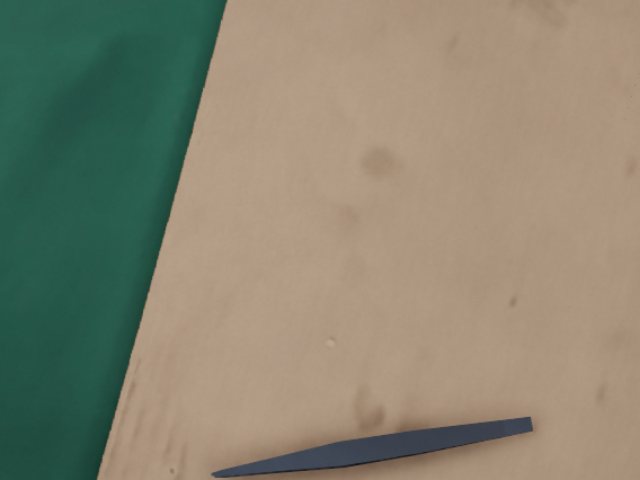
<question>depth of the dark tweezers @ (292, 461)
(1) 88.7 centimeters
(2) 239.6 centimeters
(3) 145.8 centimeters</question>
<answer>(1) 88.7 centimeters</answer>
<question>Can you tell if the point at (21, 117) is more than 60 centimeters away from the camera?
(1) Yes
(2) No</question>
<answer>(1) Yes</answer>
<question>how far away is the point at (280, 103) from the camera in this shot
(1) 92.2 centimeters
(2) 131.2 centimeters
(3) 64.7 centimeters</question>
<answer>(1) 92.2 centimeters</answer>
<question>How far away from the viewer does the point at (154, 426) sit?
(1) 879.0 centimeters
(2) 193.6 centimeters
(3) 90.9 centimeters
(4) 412.5 centimeters</question>
<answer>(3) 90.9 centimeters</answer>
<question>How far is the point at (174, 372) from where the picture was taken?
(1) 91.1 centimeters
(2) 200.3 centimeters</question>
<answer>(1) 91.1 centimeters</answer>
